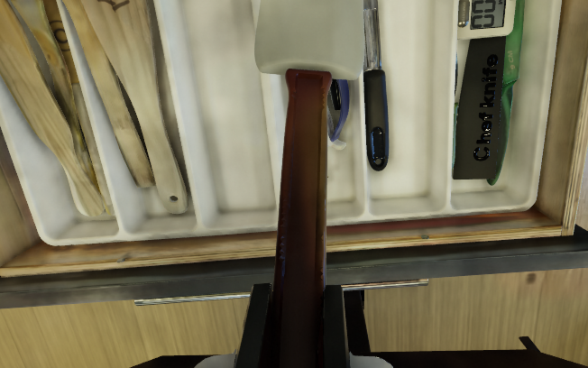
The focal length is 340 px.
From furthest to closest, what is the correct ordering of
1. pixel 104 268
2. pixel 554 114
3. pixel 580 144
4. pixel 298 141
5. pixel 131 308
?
pixel 131 308
pixel 104 268
pixel 554 114
pixel 580 144
pixel 298 141

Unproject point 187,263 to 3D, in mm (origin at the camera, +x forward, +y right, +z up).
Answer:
(369, -114, -86)

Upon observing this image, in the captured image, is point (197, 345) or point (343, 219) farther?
point (197, 345)

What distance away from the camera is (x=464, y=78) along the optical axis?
35.9 centimetres

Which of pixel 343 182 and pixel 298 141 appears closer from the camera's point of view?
pixel 298 141

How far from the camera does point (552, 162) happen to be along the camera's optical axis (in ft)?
1.09

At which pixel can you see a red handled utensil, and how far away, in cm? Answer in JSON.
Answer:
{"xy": [323, 18], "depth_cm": 14.4}

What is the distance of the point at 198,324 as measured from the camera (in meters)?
1.43

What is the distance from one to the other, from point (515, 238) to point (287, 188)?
31.8 cm

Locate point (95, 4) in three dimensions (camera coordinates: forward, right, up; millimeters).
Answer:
(322, -184, 167)

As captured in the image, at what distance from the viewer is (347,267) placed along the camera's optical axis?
32.5 cm

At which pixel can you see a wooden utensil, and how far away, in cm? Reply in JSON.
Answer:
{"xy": [123, 116], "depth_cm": 37.7}

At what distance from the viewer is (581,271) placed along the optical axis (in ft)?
4.09

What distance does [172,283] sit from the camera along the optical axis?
1.124 ft

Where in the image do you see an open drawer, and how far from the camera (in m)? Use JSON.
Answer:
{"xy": [508, 253], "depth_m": 0.315}

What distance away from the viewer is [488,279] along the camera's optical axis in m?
1.28

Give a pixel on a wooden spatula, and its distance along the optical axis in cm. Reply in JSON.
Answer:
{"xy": [36, 105], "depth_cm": 37.2}

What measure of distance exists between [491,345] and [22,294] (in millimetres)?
1617

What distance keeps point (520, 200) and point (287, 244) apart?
0.36 meters

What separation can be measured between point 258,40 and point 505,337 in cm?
167.5

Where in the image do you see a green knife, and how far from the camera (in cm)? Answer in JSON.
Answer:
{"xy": [503, 137], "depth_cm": 37.1}

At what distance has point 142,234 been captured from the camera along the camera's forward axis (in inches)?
15.90
